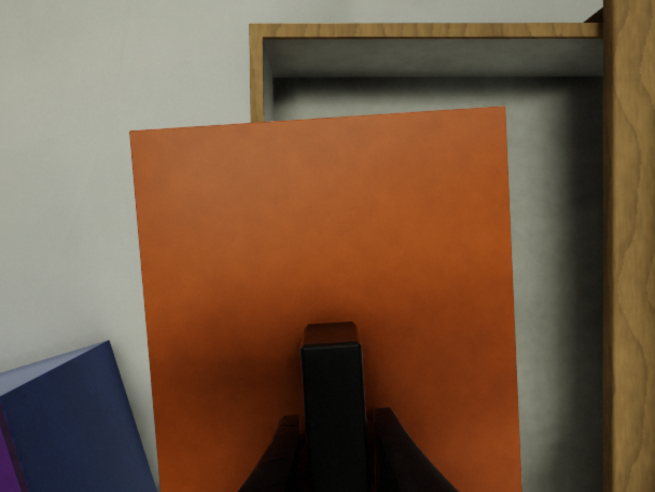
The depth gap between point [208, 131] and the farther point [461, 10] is 13 cm.
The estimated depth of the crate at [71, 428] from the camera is 19 cm.
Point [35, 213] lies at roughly 24 cm from the camera.
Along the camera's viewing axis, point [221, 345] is 12 cm out.
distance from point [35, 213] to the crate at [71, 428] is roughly 11 cm
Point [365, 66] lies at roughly 18 cm from the camera.
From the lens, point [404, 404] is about 12 cm away.
